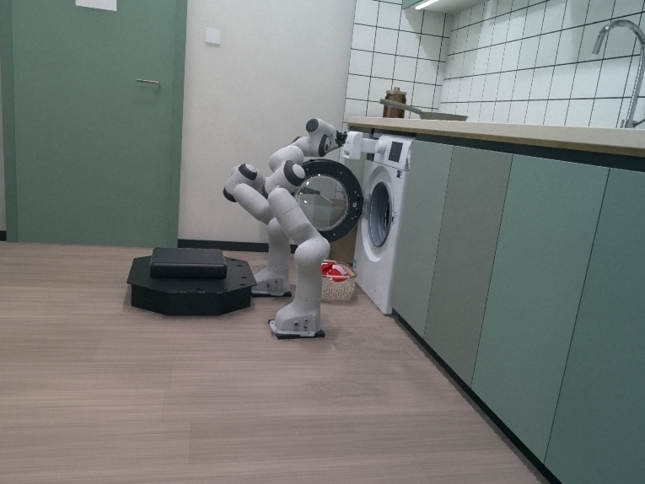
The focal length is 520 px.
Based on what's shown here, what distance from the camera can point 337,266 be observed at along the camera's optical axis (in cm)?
278.1

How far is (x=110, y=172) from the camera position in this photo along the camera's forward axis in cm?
311.4

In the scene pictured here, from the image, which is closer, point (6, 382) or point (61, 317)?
point (6, 382)

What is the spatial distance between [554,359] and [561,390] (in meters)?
0.08

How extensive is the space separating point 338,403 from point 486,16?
232.0cm

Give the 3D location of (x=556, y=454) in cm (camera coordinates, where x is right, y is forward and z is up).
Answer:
(58.8, 131.3, -53.4)

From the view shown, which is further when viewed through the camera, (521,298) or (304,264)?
(304,264)

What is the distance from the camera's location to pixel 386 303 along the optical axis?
2.49 metres

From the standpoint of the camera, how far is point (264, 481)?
1290 millimetres

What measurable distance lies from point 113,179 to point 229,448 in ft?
7.22

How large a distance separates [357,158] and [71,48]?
5.648 ft

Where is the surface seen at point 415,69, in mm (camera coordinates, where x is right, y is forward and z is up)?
(593, 3339, 1103)

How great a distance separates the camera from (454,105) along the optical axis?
323.3cm

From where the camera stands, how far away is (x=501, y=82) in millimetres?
2731

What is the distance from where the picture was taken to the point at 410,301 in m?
2.24

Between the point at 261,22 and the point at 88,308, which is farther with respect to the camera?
the point at 261,22

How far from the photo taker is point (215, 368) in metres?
1.83
